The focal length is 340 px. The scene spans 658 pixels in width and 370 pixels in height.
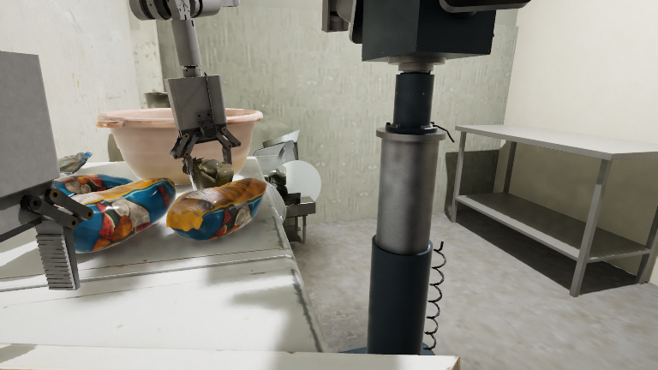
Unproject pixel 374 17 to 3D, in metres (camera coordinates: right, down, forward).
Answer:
(0.103, -0.378, 0.765)

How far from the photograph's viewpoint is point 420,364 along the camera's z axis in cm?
28.3

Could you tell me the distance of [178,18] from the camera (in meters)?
0.597

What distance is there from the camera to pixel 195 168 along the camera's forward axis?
2.215ft

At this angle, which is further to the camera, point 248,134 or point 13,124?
point 248,134

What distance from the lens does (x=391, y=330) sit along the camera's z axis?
86.8 centimetres

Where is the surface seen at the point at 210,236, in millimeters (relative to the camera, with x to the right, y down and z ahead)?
(-188, 82, 537)

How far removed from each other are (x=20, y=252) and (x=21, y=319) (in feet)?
0.651

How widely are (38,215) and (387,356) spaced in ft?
0.995

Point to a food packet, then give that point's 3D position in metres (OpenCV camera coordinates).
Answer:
(212, 219), at (-0.178, 0.053, 0.517)

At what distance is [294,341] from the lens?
1.095ft

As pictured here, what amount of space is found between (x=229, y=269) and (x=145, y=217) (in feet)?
0.593

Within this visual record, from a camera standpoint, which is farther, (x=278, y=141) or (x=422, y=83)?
(x=278, y=141)

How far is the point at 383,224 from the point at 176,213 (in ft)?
1.599

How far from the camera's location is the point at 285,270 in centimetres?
46.3

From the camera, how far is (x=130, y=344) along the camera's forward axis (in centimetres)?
32.6

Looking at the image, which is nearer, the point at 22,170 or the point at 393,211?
the point at 22,170

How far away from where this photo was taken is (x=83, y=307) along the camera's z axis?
1.242ft
